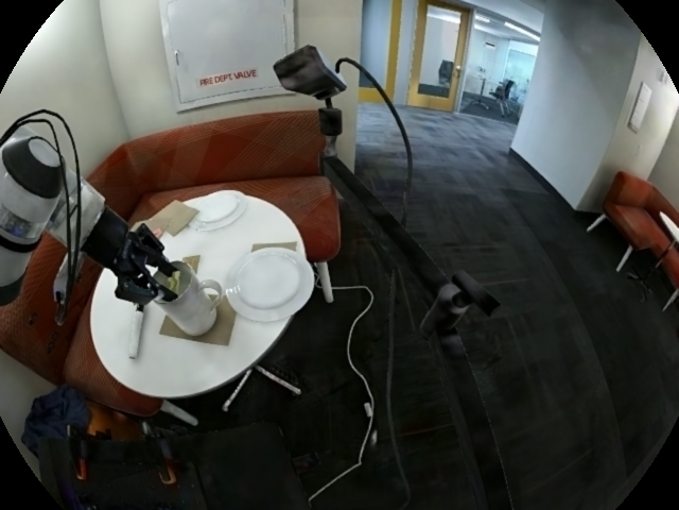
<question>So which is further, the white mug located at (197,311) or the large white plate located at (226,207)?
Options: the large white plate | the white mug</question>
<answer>the large white plate</answer>
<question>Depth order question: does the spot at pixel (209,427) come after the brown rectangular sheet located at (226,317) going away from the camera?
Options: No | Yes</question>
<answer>Yes</answer>
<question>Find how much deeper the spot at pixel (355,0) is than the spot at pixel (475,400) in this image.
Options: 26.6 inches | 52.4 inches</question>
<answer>26.6 inches</answer>
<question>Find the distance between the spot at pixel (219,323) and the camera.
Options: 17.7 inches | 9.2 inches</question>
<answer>17.7 inches</answer>
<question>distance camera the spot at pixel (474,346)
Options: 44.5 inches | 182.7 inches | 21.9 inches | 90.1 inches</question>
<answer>44.5 inches</answer>
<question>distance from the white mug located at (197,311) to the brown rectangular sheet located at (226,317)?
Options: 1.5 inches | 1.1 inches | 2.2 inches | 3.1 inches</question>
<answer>3.1 inches</answer>
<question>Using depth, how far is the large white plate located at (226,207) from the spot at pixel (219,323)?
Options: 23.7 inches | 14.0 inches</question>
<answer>14.0 inches</answer>
